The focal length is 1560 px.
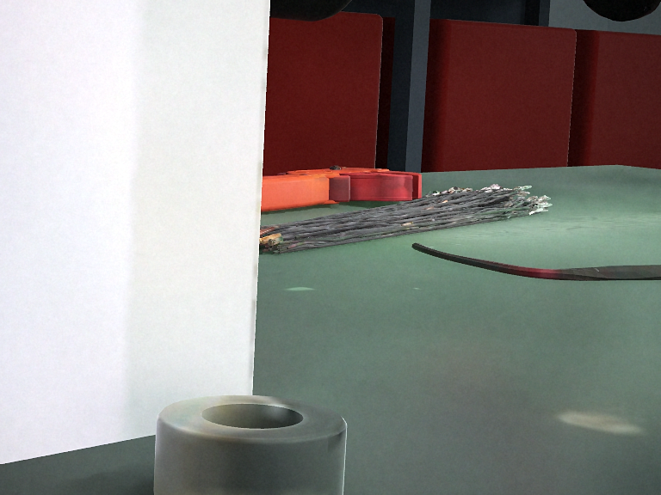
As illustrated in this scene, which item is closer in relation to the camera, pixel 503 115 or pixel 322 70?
pixel 322 70

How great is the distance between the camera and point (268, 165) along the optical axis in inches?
92.58

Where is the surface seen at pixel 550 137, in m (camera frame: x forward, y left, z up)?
(2.878, -0.407, 0.205)

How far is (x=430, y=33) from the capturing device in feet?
8.655

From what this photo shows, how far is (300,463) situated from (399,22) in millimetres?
2262

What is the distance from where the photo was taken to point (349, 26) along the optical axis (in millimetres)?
2442

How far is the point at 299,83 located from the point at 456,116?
15.52 inches

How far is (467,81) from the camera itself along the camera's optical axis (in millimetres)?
2678

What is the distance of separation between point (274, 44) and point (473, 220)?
57.80 inches

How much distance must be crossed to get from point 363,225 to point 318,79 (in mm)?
1617

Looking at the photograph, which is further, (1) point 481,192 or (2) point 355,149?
(2) point 355,149

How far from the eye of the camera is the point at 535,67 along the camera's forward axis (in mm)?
2817

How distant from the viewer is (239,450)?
1.048 ft

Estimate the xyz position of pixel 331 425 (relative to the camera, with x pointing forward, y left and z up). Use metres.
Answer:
(0.334, 0.000, -0.038)

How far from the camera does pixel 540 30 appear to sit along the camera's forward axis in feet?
9.240

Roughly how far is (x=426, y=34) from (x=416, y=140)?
174 mm

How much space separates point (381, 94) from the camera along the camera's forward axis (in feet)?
8.928

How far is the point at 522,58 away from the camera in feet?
9.133

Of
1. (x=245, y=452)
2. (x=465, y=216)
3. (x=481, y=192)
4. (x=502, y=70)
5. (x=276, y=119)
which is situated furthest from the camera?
(x=502, y=70)

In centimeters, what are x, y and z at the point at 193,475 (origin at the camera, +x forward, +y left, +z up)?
(32.3, 2.9, -4.7)

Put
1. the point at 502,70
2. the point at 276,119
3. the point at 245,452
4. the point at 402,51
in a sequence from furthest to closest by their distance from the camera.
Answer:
1. the point at 502,70
2. the point at 402,51
3. the point at 276,119
4. the point at 245,452

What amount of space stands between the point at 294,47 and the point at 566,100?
2.411 feet

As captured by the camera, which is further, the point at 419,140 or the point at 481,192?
the point at 419,140
